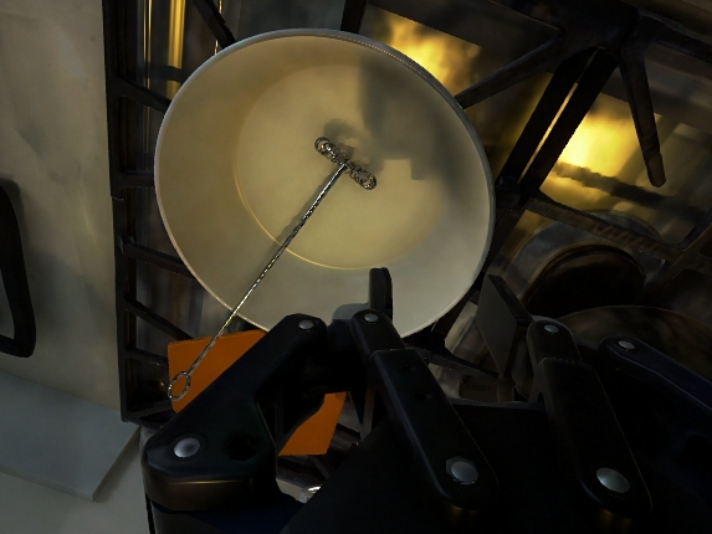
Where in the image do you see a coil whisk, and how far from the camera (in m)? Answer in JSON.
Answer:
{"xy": [216, 335], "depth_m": 0.264}

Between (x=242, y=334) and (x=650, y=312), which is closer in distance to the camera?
(x=650, y=312)

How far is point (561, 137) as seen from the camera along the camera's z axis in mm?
264

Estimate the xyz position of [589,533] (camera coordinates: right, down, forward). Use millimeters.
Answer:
(37, 42, 67)

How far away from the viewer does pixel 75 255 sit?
0.416 meters

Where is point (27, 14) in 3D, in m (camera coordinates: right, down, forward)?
(-0.232, -0.179, 0.294)

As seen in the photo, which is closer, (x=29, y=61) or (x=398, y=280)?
(x=398, y=280)

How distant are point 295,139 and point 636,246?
0.226 metres

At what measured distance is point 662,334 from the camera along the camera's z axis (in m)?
0.252

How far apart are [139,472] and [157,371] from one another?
13.9 cm

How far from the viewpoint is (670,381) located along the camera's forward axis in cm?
10.3

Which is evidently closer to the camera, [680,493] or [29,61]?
[680,493]

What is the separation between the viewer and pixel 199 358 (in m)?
0.267

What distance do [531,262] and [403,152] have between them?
0.581 ft

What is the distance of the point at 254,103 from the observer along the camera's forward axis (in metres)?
0.249

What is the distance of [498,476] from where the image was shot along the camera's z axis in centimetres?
7.7

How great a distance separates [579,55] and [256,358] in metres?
0.251

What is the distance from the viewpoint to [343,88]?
9.34 inches
